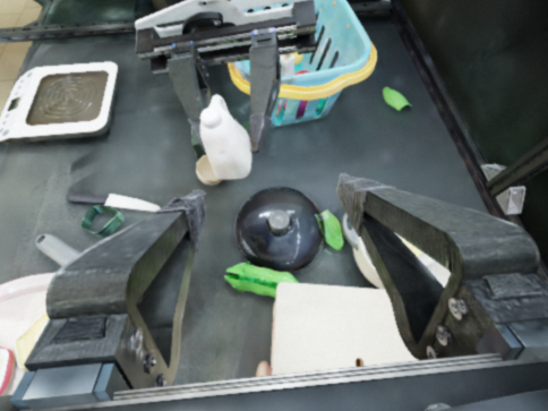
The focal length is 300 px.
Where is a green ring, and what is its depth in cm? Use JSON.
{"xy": [88, 215], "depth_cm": 39.8}
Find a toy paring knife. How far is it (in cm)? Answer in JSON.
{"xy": [137, 203], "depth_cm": 41.4}
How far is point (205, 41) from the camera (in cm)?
24.3
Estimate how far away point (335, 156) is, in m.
0.454
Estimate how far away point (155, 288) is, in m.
0.110
